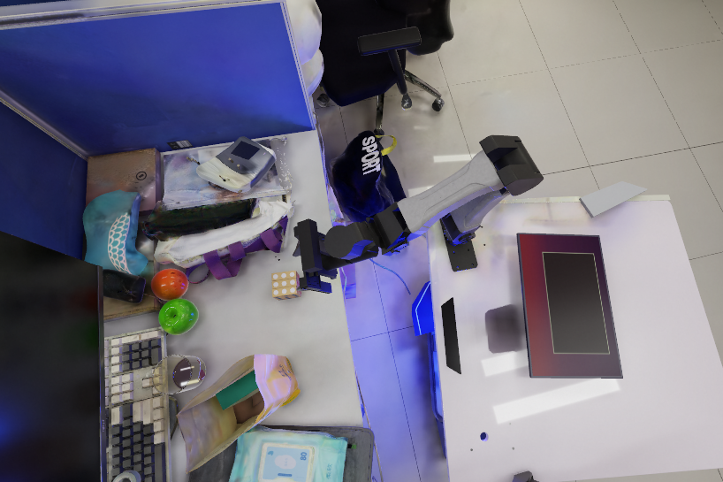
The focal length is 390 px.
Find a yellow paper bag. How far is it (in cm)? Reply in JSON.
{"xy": [282, 385], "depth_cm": 77.2}
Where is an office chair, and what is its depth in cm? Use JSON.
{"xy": [375, 40], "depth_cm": 139.9}
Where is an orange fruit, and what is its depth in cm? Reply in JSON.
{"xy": [172, 280], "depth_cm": 89.3}
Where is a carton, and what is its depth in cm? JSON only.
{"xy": [139, 165], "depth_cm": 102.2}
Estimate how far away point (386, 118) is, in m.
2.024
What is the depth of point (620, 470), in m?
0.894
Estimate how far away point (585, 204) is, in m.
1.102
